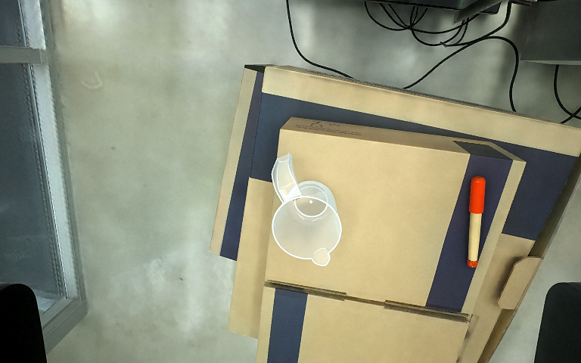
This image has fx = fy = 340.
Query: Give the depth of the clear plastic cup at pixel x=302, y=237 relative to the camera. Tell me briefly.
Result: Roughly 45.5 centimeters.
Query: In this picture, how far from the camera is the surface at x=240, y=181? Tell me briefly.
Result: Close to 89.6 centimeters.
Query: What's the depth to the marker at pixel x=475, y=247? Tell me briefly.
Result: Approximately 45.8 centimeters.
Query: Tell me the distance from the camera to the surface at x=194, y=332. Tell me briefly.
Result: It's roughly 156.5 centimeters from the lens.
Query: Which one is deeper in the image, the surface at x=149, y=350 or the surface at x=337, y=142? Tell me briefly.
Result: The surface at x=149, y=350, by depth.
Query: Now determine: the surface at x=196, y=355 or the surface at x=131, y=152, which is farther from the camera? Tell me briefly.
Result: The surface at x=196, y=355, by depth.
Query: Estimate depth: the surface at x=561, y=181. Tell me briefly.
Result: It's about 53.1 centimeters away.
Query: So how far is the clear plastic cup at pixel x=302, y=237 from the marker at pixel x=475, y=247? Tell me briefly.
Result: Around 23.6 centimeters.
